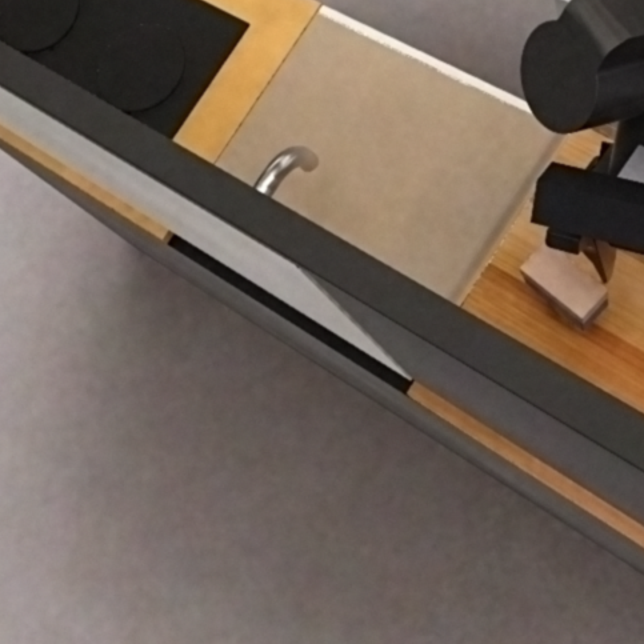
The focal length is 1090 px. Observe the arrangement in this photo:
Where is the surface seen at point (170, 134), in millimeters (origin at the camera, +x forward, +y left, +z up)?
(986, 138, 170)

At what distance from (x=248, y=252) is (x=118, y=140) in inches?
7.64

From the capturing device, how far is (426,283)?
879 millimetres

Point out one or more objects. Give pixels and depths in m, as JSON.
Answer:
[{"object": "plain wooden flat block", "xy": [547, 266], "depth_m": 0.781}]

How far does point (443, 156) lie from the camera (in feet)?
2.97

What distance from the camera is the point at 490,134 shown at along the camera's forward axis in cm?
89.8

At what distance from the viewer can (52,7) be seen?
106.0 centimetres

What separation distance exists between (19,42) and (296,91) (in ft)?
0.98

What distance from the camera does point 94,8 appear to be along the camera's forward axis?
1051 millimetres

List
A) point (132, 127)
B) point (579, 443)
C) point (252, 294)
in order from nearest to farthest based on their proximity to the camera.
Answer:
point (132, 127) → point (579, 443) → point (252, 294)

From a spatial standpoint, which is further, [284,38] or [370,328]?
[284,38]

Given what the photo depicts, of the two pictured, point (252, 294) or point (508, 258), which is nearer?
point (508, 258)

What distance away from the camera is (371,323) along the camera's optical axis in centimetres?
64.6

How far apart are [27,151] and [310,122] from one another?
282 mm

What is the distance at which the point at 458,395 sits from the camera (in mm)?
733

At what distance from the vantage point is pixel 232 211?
0.48 m

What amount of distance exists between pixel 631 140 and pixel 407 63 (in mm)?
366

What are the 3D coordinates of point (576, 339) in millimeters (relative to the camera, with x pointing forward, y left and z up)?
(831, -194, -13)
